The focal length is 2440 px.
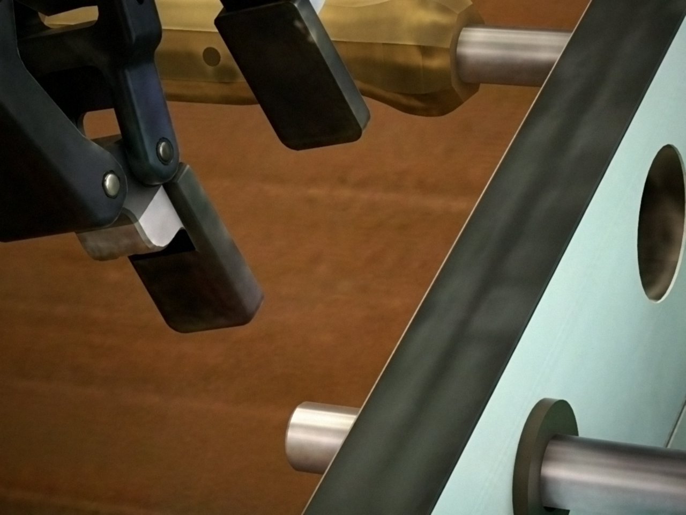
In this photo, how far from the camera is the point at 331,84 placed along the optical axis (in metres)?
0.530

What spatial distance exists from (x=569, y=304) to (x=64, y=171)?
0.450ft

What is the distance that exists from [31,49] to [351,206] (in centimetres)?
154.8

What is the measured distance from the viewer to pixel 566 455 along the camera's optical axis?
51.7 centimetres

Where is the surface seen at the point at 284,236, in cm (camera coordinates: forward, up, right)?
(200.6, 1.7, -4.8)

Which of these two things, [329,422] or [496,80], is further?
[496,80]

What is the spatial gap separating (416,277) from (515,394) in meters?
1.417

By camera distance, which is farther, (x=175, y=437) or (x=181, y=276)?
(x=175, y=437)

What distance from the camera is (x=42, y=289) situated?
201.7 centimetres

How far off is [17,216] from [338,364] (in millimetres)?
1409

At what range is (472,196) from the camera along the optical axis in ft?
6.546

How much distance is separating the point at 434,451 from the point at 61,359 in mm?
1472

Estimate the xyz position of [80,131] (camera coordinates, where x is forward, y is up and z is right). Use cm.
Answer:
(48.7, 2.5, -5.2)

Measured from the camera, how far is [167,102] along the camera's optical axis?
2.200 meters

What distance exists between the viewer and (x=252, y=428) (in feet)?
5.988

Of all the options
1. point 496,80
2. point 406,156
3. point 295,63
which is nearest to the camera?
point 295,63

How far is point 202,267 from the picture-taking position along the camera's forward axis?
48.9 cm

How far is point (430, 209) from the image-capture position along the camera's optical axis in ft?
6.540

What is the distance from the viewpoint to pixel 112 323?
77.22 inches

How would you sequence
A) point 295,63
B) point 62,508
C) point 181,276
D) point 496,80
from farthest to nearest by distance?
point 62,508 → point 496,80 → point 295,63 → point 181,276

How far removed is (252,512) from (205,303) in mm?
1271

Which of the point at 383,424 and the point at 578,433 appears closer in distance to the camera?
the point at 383,424

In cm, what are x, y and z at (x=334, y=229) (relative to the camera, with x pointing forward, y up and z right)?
(199.9, 2.3, -0.7)
